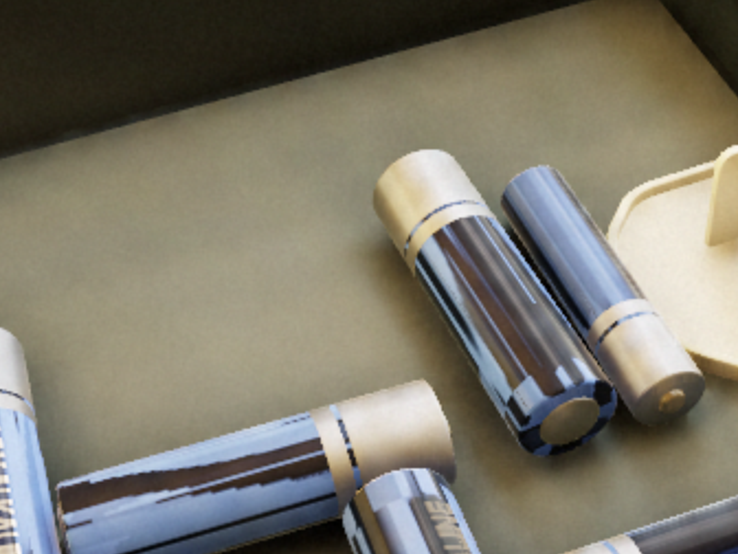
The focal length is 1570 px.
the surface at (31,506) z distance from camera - 0.19 m
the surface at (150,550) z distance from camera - 0.19 m
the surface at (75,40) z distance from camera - 0.25 m
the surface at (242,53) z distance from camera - 0.26 m
